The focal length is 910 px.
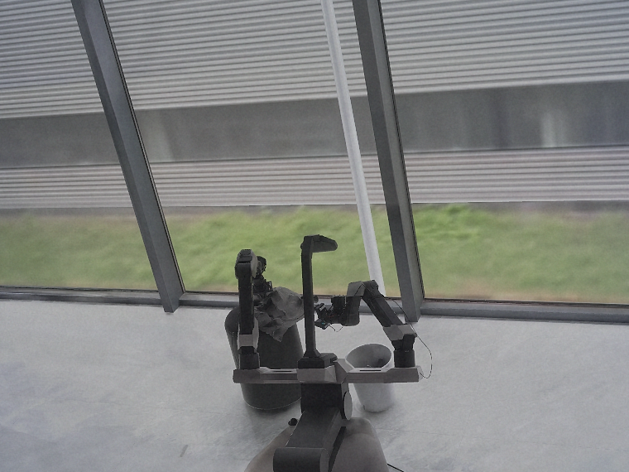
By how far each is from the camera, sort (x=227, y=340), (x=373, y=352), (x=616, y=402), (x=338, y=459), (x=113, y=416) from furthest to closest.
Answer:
(x=227, y=340), (x=113, y=416), (x=373, y=352), (x=616, y=402), (x=338, y=459)

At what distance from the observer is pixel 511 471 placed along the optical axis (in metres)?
3.666

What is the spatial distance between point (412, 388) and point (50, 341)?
7.423ft

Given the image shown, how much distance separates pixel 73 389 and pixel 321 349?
52.67 inches

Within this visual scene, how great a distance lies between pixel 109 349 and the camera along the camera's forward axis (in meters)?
5.111

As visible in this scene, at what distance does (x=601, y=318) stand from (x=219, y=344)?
1.984 meters

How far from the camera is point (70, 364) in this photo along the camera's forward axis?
5050mm

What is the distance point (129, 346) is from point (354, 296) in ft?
5.898

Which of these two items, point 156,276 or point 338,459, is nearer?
point 338,459

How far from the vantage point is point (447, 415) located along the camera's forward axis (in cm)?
405.1

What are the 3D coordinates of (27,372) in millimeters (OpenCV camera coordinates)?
(-1595, 757, 5068)

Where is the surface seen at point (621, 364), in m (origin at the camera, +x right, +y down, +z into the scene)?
(1.394, 0.584, 4.127)

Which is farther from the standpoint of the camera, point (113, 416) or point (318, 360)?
point (113, 416)

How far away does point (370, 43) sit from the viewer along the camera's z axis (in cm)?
412.0

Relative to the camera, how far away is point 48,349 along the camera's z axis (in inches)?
206.42

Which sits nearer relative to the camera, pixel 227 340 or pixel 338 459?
pixel 338 459

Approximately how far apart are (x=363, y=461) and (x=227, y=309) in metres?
1.993

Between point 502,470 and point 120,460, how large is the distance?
68.67 inches

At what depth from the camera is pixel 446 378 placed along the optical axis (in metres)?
4.290

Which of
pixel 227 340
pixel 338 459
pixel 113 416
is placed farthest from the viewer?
pixel 227 340

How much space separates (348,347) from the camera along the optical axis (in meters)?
4.676

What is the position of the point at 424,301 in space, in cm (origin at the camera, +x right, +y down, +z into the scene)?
(58.4, 34.6, 485.3)

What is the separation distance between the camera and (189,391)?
4.603 metres
